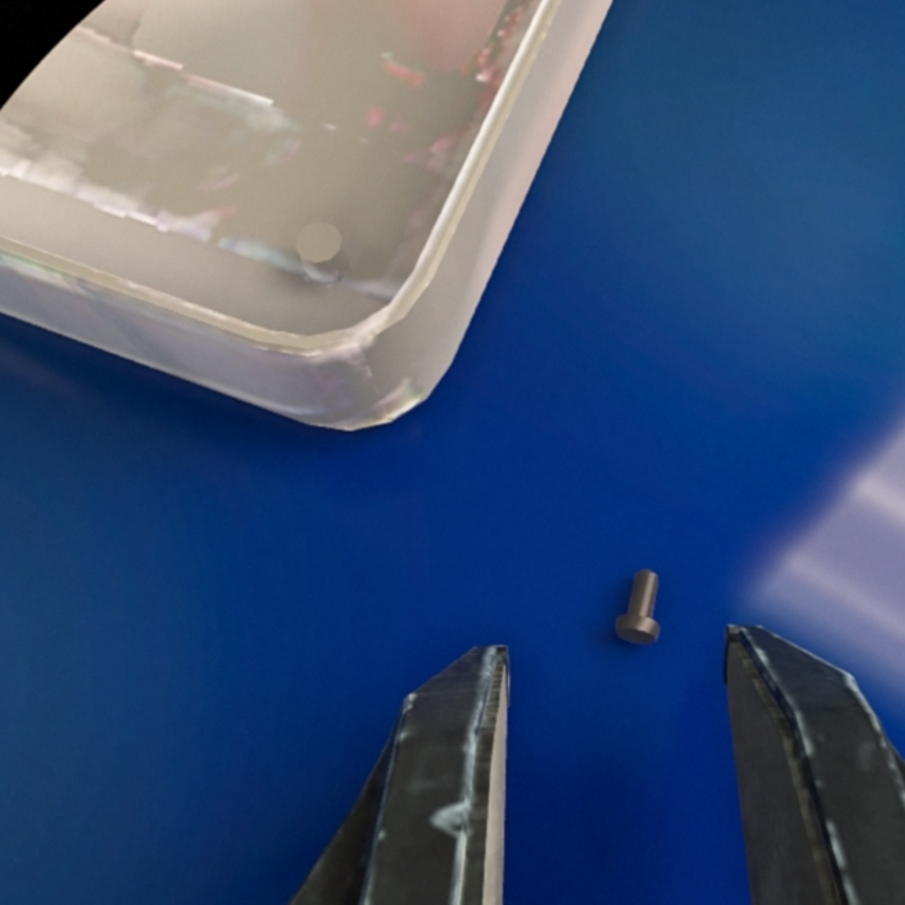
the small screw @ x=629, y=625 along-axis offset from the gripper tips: 1.0 centimeters
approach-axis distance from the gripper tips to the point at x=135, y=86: 6.6 centimeters
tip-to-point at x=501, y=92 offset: 1.2 centimeters to the left, 5.1 centimeters up and 3.5 centimeters forward
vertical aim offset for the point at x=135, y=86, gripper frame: 4.7 centimeters up
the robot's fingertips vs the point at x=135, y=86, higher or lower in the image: lower
